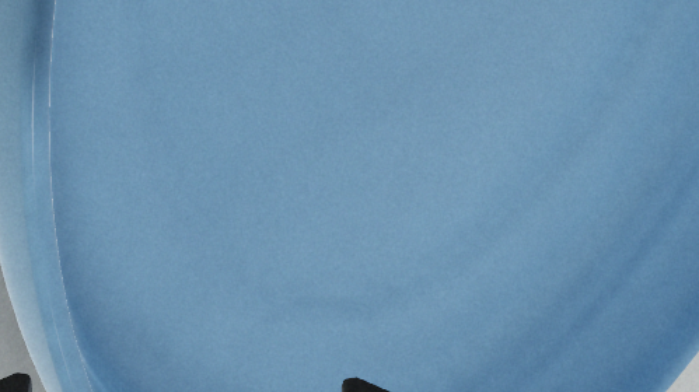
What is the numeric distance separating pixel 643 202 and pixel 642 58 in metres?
0.026

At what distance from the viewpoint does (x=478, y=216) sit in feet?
0.853

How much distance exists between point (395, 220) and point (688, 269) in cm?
6.9

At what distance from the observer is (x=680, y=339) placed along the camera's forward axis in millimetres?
282

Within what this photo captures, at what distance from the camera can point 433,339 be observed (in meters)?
0.258

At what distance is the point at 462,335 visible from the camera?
0.867 ft

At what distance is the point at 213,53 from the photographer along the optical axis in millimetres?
197

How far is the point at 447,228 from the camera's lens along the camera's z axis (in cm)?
25.4

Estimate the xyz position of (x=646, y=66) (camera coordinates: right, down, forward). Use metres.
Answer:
(0.049, -0.022, 0.280)

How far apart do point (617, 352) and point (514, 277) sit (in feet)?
0.076

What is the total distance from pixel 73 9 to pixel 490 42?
0.282 feet

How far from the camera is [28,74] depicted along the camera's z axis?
0.462 feet

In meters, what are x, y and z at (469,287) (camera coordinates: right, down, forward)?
(0.019, 0.014, 0.262)

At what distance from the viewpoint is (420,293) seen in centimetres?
25.3

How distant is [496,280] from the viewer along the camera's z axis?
26.8cm

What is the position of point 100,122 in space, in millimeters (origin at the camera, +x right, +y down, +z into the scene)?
(-28, -8, 183)
